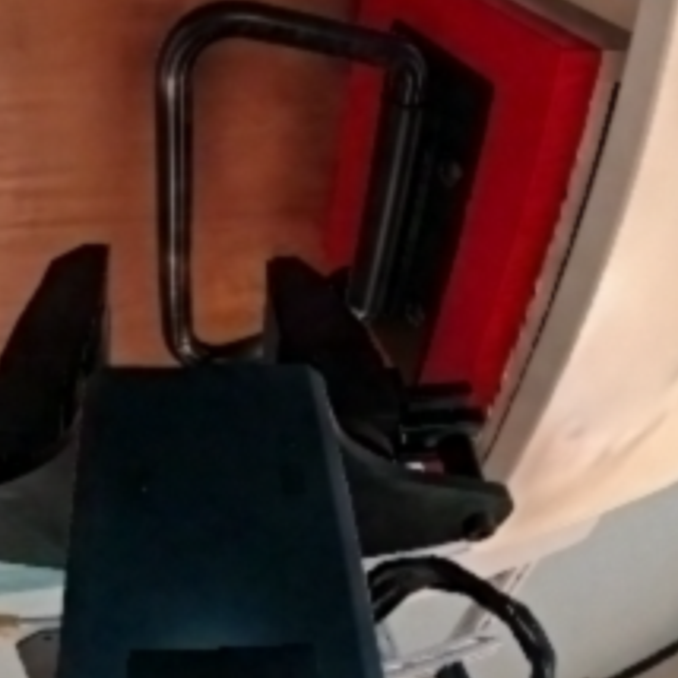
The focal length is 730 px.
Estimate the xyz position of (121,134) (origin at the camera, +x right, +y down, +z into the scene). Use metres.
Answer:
(-0.058, -0.054, 0.185)

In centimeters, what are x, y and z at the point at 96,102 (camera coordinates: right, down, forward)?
(-6.3, -6.1, 17.6)

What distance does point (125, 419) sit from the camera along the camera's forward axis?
78 mm

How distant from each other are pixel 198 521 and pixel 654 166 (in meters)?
0.10

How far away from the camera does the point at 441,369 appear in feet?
0.59

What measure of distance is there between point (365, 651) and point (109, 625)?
2.3 centimetres

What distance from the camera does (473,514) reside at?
0.384 ft

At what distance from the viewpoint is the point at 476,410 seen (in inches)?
5.11

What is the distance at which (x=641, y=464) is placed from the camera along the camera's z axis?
0.20 meters

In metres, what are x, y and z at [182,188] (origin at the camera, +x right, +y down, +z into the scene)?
(-0.034, -0.033, 0.155)

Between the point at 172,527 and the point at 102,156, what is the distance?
14.4cm

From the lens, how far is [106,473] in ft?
0.24

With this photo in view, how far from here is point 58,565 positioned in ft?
0.36

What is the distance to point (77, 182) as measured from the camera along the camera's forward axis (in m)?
0.19

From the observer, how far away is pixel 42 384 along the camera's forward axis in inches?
4.27
